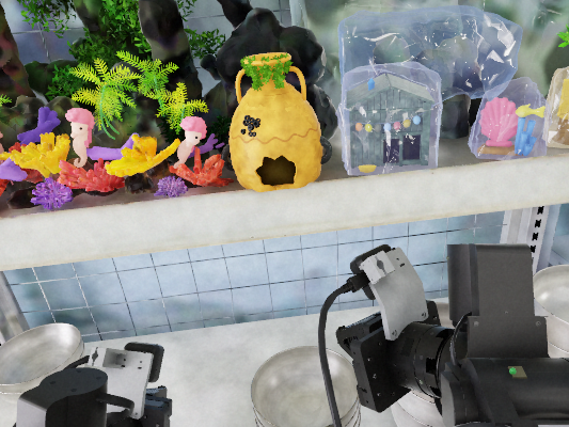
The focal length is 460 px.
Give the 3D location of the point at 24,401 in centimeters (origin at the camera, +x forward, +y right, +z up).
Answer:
(39.8, -22.1, -16.0)

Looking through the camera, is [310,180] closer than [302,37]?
Yes

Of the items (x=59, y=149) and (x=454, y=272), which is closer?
(x=454, y=272)

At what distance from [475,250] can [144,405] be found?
402mm

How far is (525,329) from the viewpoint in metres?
0.30

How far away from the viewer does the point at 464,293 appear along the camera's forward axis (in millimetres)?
329

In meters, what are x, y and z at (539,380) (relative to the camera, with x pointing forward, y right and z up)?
(0.249, 0.142, -0.093)

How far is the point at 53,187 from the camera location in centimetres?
37.4

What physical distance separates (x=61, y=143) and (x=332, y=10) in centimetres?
28.6

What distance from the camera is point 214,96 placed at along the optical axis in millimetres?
437

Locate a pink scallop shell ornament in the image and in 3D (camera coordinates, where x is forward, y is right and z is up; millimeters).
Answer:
(521,111), at (353, 187, 80)

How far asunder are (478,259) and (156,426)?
0.39 meters

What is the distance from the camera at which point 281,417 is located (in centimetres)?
53.5

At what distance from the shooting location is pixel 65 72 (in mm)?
477

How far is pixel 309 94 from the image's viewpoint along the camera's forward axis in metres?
0.42

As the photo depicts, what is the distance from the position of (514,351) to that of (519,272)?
0.172 ft

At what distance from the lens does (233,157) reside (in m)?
0.37

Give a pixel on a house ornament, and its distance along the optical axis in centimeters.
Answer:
[409,117], 35.4 centimeters

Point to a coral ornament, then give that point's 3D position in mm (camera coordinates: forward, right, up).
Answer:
[64,173], at (366, -171, 31)

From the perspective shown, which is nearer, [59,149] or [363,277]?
[59,149]
